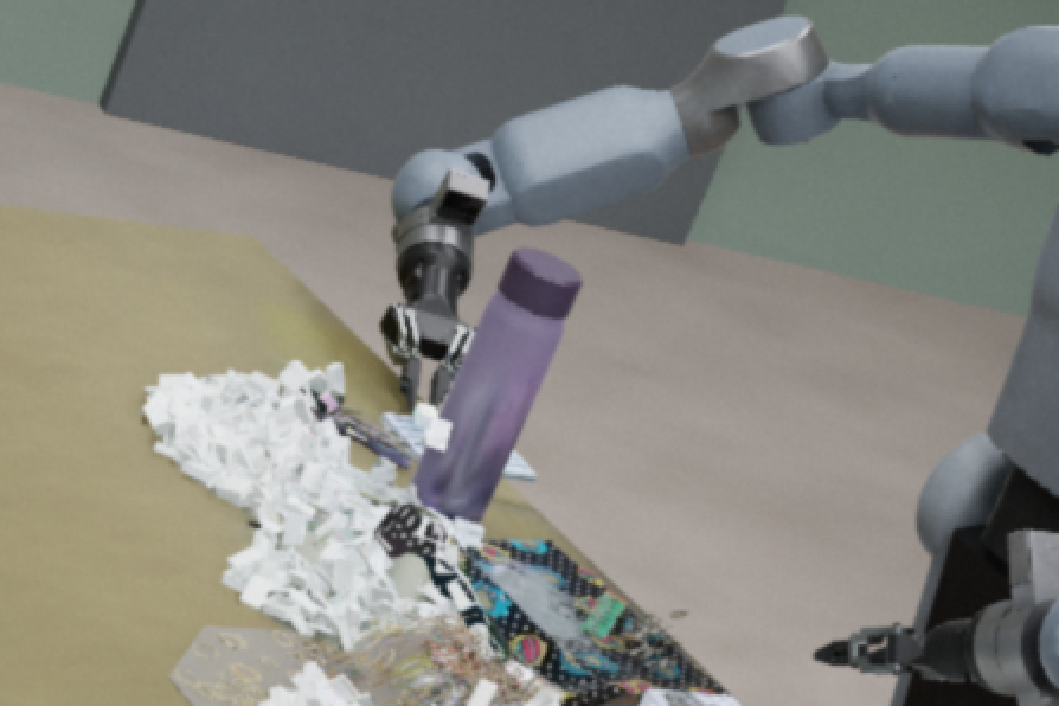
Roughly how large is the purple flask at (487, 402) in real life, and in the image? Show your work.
Real size ~ 20.5 cm
Endpoints: (440, 513), (528, 310)
Apparent size = sqrt((528 - 440)**2 + (513 - 310)**2) = 221 px
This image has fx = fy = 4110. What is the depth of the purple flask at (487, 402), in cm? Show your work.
Distance = focal length * real size / apparent size = 4110 * 20.5 / 221 = 381.2 cm
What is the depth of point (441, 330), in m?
3.888
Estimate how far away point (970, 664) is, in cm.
322.3
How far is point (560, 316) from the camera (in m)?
3.593
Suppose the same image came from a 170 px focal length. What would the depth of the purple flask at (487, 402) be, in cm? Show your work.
Distance = focal length * real size / apparent size = 170 * 20.5 / 221 = 15.8 cm
